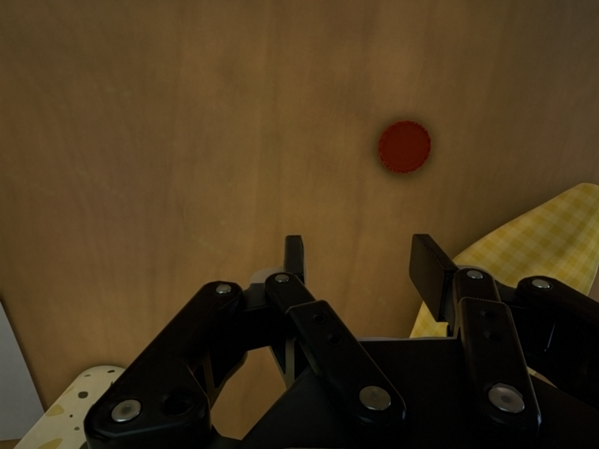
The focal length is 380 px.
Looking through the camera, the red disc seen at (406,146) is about 22.9 centimetres away.
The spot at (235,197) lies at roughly 24.0 centimetres from the camera.
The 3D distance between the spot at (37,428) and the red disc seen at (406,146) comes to 27.5 centimetres.
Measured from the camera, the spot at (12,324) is 26.4 centimetres away.
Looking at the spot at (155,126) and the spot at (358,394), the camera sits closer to the spot at (358,394).
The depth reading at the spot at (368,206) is 24.6 centimetres.
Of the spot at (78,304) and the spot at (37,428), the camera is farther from the spot at (78,304).
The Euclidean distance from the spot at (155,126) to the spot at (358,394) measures 19.9 centimetres.
